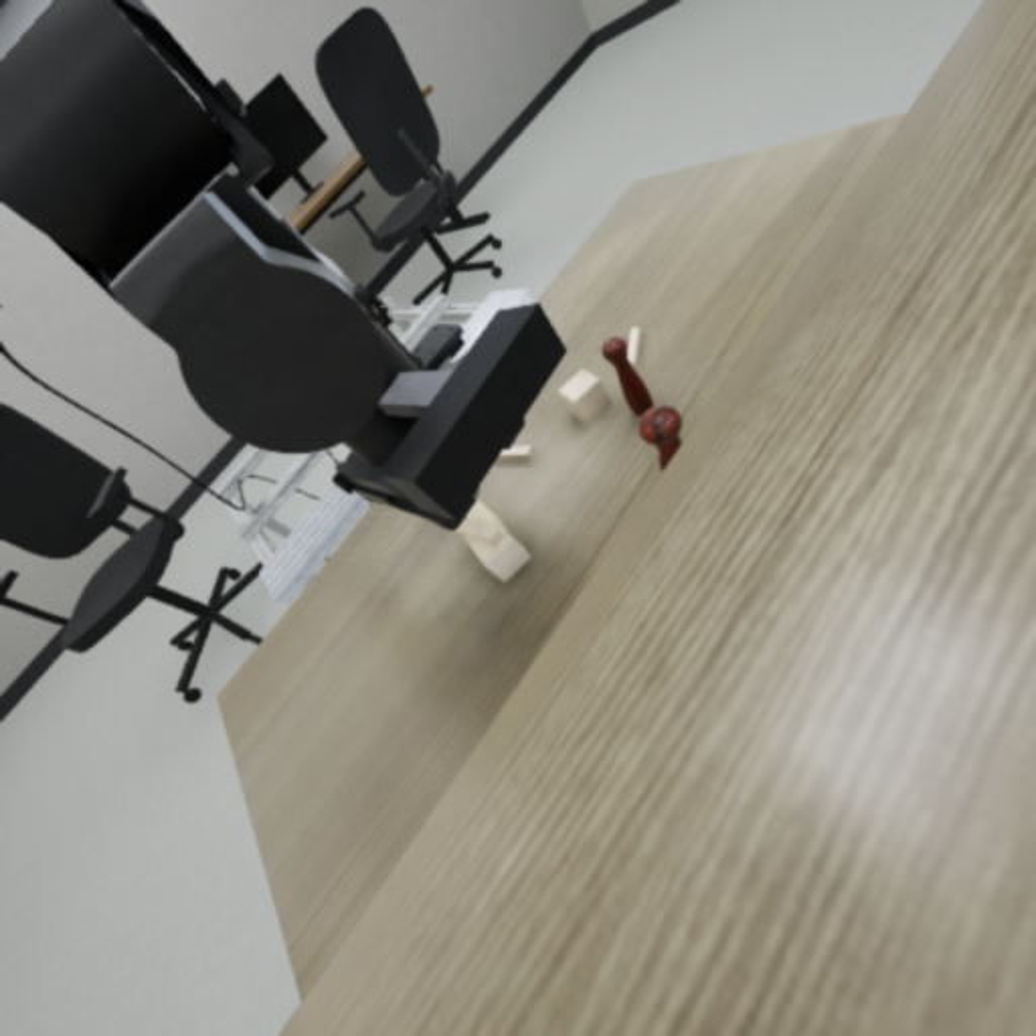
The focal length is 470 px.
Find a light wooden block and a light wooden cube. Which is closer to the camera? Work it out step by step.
Light wooden block: pixel (508, 555), depth ~ 35.3 cm
Light wooden cube: pixel (583, 385), depth ~ 39.8 cm
Compare the depths: 35.3 < 39.8
Closer to the camera: light wooden block
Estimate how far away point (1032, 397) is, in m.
0.126
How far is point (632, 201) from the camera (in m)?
0.597
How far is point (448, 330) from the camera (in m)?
0.633
